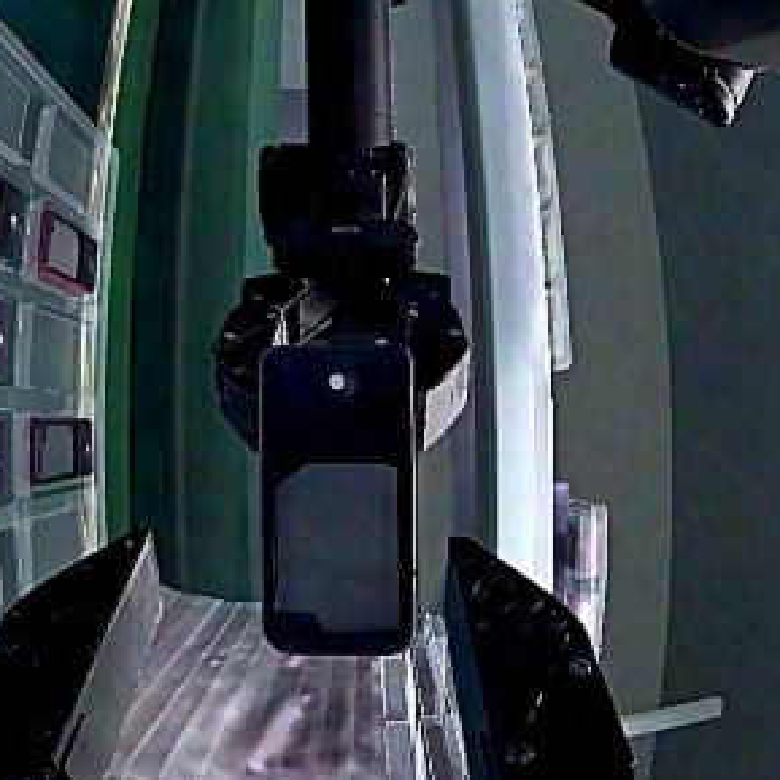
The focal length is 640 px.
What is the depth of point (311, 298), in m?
0.311
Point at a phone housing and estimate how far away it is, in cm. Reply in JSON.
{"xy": [327, 595], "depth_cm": 20.3}
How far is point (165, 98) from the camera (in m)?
0.923
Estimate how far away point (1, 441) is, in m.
0.398
